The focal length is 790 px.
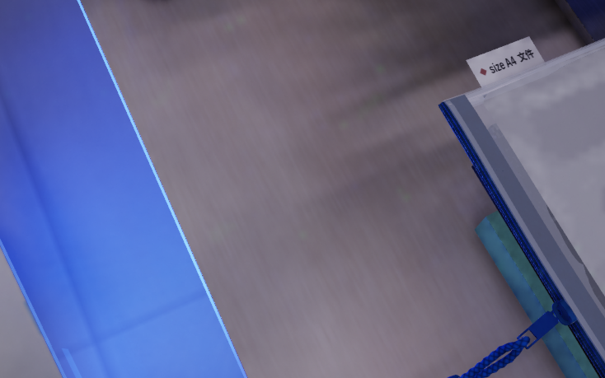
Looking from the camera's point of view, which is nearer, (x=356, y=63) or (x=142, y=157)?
(x=356, y=63)

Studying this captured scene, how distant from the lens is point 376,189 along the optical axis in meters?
0.481

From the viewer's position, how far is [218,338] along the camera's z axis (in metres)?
1.190

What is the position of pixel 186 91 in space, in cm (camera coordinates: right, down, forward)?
(-7.3, -6.2, 49.9)

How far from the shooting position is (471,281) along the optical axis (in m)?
0.462

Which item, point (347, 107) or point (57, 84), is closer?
point (347, 107)

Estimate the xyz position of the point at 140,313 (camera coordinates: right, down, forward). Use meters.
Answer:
(-0.245, 0.188, 1.197)

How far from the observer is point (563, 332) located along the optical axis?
1.407ft

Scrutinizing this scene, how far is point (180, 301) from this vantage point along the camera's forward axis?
1.208m

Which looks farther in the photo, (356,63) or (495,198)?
(356,63)

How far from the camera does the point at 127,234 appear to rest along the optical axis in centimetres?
124.4

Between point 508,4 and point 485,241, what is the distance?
0.178m

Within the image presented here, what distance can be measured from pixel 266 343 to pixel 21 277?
86.9 cm

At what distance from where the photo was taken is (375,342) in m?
0.444

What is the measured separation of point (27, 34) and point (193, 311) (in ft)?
1.884

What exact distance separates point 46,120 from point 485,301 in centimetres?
102.0

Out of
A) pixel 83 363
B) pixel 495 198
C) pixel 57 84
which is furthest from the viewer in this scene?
pixel 57 84

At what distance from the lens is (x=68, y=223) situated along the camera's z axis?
124.5cm

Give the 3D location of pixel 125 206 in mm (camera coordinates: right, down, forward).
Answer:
(-281, 28, 1262)

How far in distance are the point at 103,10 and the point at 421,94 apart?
0.214 m

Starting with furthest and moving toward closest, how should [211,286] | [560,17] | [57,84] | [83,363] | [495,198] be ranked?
[57,84]
[83,363]
[560,17]
[211,286]
[495,198]

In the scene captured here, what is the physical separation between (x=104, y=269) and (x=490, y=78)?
0.933m

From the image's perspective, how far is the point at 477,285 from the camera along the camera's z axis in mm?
461
